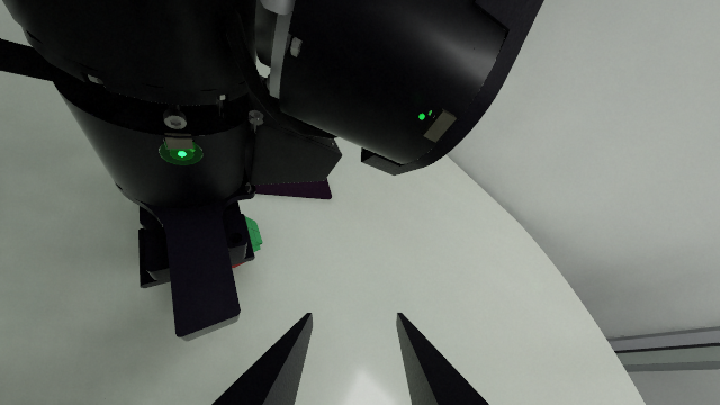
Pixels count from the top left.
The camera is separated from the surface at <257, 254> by 0.259 m.
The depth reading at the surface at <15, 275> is 0.164 m.
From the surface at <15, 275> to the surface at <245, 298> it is 0.160 m.
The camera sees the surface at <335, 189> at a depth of 0.389 m.
